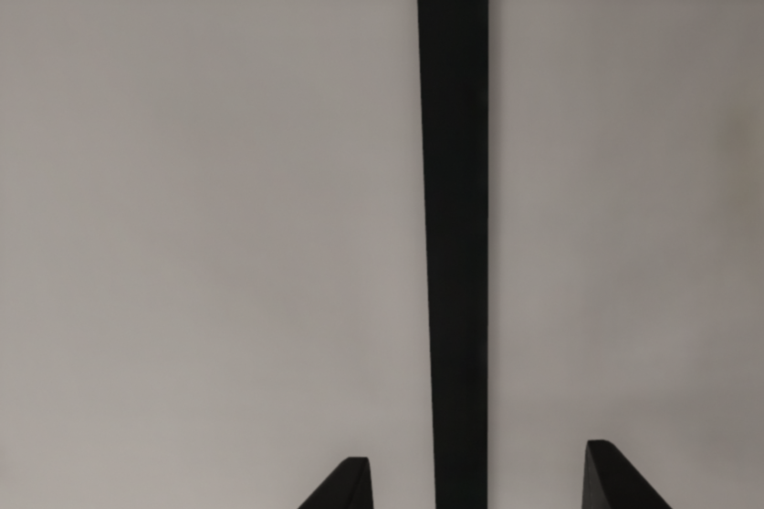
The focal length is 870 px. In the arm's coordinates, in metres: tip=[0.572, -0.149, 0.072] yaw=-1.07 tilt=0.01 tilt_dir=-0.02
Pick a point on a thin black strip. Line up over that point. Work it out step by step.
Thin black strip: pixel (453, 137)
Going straight down, the gripper lands at: (478, 419)
Error right in the image: about -0.003 m
Error up in the image: about 0.043 m
Image right, in the arm's axes = (cos(yaw), sin(yaw)) = (cos(-1.07), sin(-1.07)) = (0.480, -0.877)
Image up, in the arm's axes = (-sin(yaw), cos(yaw)) = (0.877, 0.480)
Move = error right * image right + error up * image up = -0.003 * (0.480, -0.877) + 0.043 * (0.877, 0.480) = (0.036, 0.023) m
New position = tip + move = (0.572, -0.149) + (0.036, 0.023) = (0.608, -0.126) m
Distance to move = sqrt(0.036^2 + 0.023^2) = 0.043 m
Lined up already (within 0.02 m)? 0.043 >= 0.02, so no
